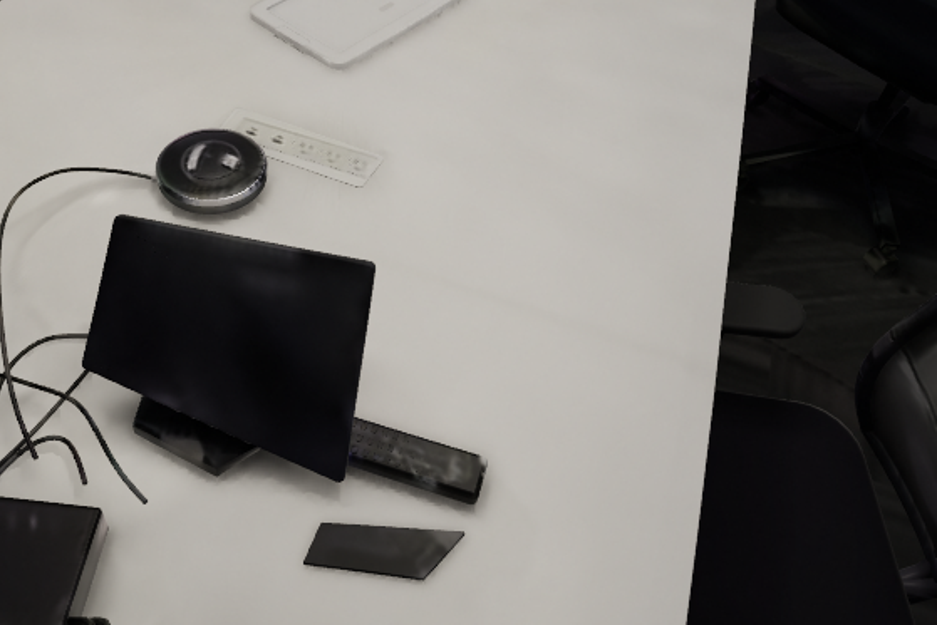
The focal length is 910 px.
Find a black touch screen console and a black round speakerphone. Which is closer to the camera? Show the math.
Black touch screen console: pixel (260, 377), depth ≈ 85.6 cm
Black round speakerphone: pixel (205, 185), depth ≈ 110.5 cm
Compare the depths: 85.6 < 110.5
Closer to the camera: black touch screen console
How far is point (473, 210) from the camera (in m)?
1.156
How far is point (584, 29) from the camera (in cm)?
145.6
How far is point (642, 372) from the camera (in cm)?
100.1
